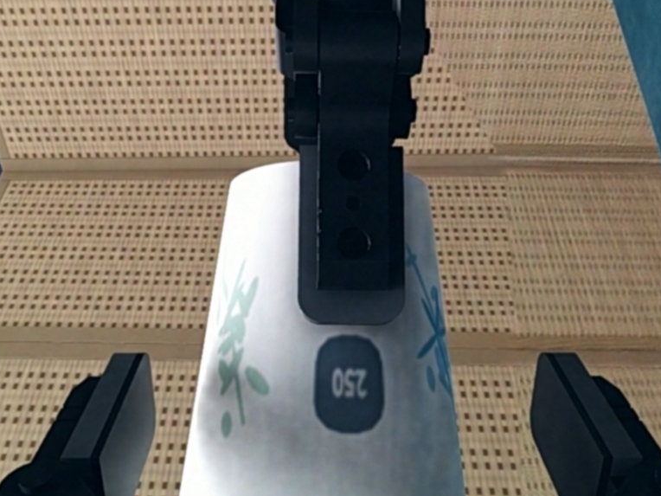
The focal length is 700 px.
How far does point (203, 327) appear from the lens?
3.981ft

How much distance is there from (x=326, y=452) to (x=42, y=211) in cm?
140.6

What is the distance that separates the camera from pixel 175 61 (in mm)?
1353

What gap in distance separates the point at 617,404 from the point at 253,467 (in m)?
0.07

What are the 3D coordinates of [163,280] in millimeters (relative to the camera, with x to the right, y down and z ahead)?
(-307, 61, 1289)

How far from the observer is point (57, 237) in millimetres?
1363

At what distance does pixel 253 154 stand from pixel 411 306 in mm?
1364

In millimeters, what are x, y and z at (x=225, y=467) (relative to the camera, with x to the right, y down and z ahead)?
(-22, 46, 146)

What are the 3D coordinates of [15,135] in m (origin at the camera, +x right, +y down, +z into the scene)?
(-0.654, -0.233, 1.448)

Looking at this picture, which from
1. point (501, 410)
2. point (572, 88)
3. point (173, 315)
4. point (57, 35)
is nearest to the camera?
point (501, 410)

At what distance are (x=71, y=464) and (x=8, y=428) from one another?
107.9cm

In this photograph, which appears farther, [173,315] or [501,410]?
[173,315]

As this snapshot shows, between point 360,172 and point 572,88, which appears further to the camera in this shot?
point 572,88

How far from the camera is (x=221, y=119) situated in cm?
143.7

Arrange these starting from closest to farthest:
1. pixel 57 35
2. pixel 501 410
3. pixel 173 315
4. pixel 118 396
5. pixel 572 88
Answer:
pixel 118 396
pixel 501 410
pixel 173 315
pixel 57 35
pixel 572 88

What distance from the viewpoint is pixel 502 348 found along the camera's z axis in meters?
1.20

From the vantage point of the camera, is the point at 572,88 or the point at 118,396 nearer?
the point at 118,396

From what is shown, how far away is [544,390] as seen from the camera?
15.0 centimetres

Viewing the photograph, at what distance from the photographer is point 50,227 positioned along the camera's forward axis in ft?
4.54

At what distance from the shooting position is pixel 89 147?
1.47m

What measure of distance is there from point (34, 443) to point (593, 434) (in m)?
1.08

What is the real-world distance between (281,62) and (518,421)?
1033 millimetres

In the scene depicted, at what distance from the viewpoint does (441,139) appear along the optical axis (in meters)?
1.48
